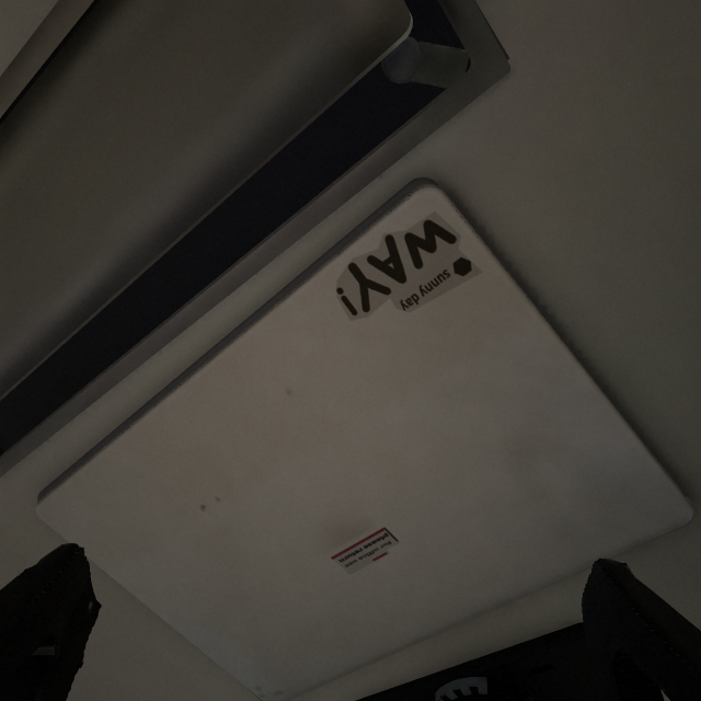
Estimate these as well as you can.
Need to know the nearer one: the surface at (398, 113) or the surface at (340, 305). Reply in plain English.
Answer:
That's the surface at (340, 305).
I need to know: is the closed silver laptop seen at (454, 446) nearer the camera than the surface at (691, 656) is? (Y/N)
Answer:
N
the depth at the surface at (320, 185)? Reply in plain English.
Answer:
I'd say 34cm.
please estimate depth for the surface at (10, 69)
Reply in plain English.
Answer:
About 24cm from the camera.
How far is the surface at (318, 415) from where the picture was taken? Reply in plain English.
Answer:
Around 27cm.
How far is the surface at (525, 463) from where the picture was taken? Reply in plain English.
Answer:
I'd estimate 27cm.
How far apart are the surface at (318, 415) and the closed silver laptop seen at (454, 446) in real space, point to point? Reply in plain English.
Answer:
Somewhere around 7cm.
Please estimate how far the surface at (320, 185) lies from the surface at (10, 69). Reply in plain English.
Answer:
Around 17cm, point to point.
